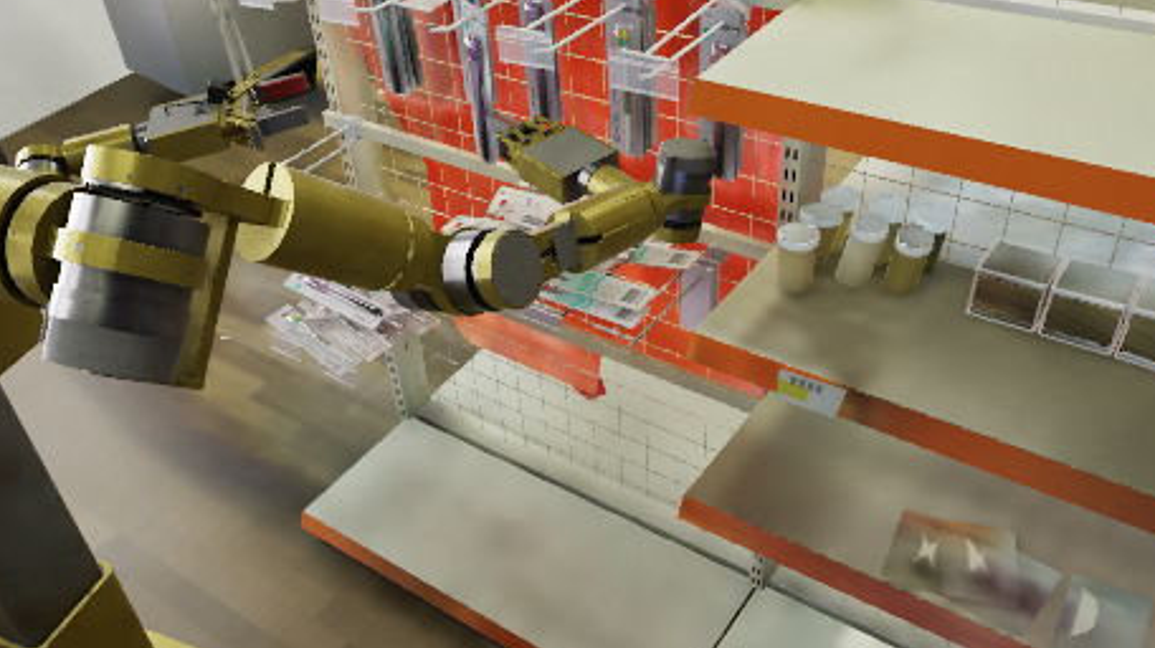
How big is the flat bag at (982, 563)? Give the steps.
Physical size ≈ 9.3 cm
Edges: (942, 563), (1018, 563)
Size in the image = 1018 - 942 = 76 px
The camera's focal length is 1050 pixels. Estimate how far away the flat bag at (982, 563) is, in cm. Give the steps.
Depth = focal length * physical size / size in the image = 1050 * 9.3 / 76 = 128.5 cm
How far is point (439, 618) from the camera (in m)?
2.174
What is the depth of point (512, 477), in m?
2.275
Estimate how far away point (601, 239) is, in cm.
102.1
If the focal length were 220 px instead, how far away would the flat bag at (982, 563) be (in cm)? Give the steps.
Depth = focal length * physical size / size in the image = 220 * 9.3 / 76 = 26.9 cm
